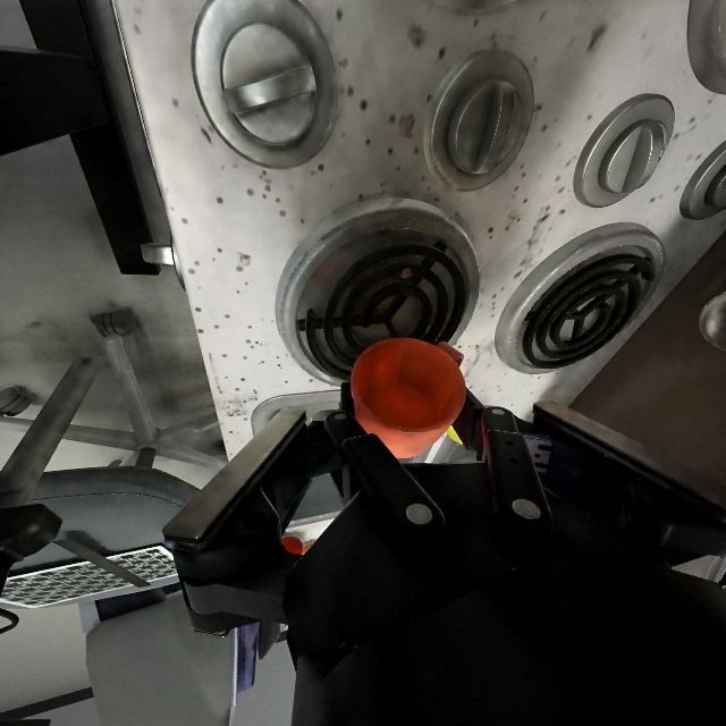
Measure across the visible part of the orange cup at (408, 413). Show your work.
Real size ≈ 6.2 cm
Edges: (408, 338), (408, 458)
Size in pixels = 458 - 338 = 120 px
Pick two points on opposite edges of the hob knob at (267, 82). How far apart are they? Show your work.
Real size ≈ 3.3 cm
Edges: (227, 103), (309, 62)
Size in pixels = √((309 - 227)² + (103 - 62)²) = 92 px
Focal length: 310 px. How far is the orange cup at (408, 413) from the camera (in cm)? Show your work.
Depth = focal length × real size / size in pixels = 310 × 6.2 / 120 = 16.0 cm
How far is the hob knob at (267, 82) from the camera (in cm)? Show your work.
Depth = focal length × real size / size in pixels = 310 × 3.3 / 92 = 11.1 cm
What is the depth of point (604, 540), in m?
0.07
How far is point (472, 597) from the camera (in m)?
0.04
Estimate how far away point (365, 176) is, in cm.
14.8
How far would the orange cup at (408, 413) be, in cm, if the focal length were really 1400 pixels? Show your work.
Depth = focal length × real size / size in pixels = 1400 × 6.2 / 120 = 72.3 cm
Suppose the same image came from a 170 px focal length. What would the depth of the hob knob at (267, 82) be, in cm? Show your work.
Depth = focal length × real size / size in pixels = 170 × 3.3 / 92 = 6.1 cm
